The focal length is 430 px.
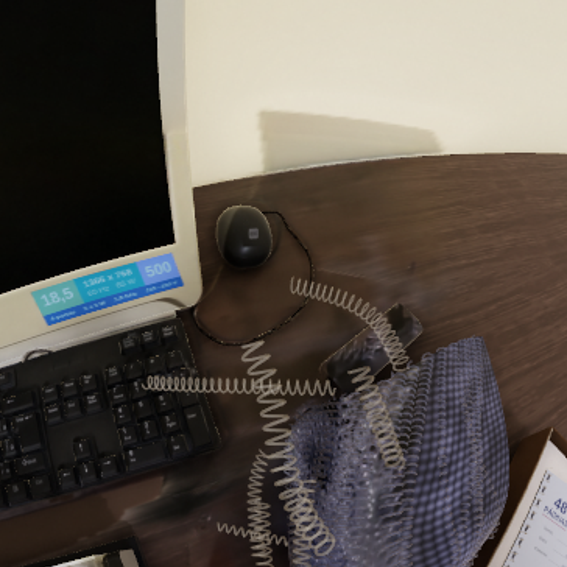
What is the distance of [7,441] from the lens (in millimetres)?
299

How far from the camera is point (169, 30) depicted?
24.9cm

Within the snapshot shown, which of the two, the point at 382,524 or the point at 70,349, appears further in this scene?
the point at 70,349

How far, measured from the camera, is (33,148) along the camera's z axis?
25.8cm

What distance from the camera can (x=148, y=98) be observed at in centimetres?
27.4

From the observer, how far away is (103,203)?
1.007ft

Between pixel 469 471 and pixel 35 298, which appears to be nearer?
pixel 469 471

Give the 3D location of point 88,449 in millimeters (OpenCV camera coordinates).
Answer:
(-163, 128, 309)

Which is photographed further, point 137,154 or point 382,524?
point 137,154

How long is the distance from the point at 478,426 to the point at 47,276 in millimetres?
378

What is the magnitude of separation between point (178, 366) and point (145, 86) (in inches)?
8.93

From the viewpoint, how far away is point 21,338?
34.1cm

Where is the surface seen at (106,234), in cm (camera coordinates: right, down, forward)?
(-14.1, -4.2, 32.4)

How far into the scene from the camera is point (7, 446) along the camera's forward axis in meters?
0.296

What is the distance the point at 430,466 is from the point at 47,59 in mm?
369

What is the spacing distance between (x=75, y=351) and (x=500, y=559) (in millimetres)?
420

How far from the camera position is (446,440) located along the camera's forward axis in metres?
0.279

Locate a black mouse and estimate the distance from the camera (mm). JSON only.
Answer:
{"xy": [246, 240], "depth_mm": 436}
